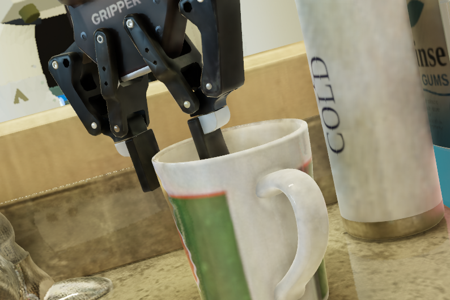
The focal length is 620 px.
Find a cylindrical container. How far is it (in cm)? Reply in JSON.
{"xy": [351, 36], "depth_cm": 40.6}
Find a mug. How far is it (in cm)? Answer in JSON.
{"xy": [230, 205], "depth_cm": 32.7}
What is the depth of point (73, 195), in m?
0.512
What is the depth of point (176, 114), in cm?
51.4
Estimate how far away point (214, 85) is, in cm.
34.1
